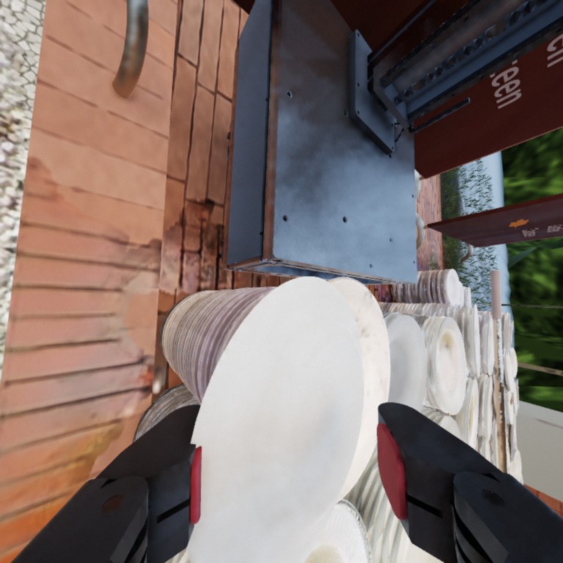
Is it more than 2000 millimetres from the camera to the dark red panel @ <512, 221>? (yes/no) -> no
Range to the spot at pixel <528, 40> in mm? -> 310 millimetres
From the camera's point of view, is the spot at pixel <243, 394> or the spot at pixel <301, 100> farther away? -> the spot at pixel <301, 100>
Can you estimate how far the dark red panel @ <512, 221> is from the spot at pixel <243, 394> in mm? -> 1756 millimetres
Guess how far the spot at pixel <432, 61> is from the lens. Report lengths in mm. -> 364 millimetres
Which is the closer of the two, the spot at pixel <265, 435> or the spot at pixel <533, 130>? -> the spot at pixel <265, 435>
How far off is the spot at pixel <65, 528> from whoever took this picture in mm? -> 63 millimetres
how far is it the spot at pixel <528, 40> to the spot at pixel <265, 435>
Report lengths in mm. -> 637 millimetres
